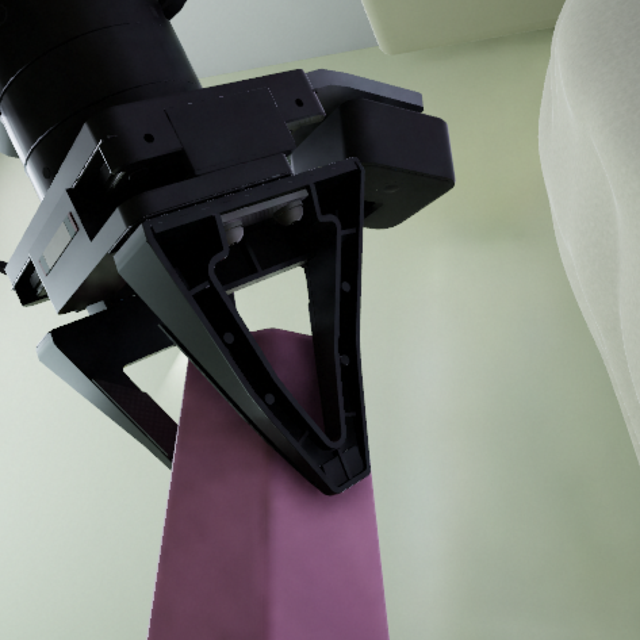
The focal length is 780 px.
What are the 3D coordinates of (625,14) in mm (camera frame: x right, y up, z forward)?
(424, 426, 1102)

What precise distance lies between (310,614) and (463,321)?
171.4 centimetres

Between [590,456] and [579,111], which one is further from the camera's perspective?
[590,456]

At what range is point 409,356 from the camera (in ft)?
6.140

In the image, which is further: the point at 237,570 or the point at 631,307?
the point at 631,307

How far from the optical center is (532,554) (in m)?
1.635

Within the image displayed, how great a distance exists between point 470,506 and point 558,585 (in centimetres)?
22.9

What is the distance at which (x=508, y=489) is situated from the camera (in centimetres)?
169.5

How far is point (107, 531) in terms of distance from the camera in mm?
1965

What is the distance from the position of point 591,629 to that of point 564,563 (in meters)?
0.129

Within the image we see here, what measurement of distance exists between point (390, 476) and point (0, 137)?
1.575 meters

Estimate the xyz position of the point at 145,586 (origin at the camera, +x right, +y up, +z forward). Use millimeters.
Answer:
(-428, -651, 1880)

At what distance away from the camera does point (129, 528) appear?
1.948 m

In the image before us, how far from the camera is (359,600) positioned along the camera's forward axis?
188mm

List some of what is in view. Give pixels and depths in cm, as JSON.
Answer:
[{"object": "pink hexagonal cup", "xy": [229, 609], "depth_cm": 17.9}]

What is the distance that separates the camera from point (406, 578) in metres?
1.696

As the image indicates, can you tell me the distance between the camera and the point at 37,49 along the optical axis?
0.198 m

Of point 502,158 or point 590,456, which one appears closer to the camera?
point 590,456
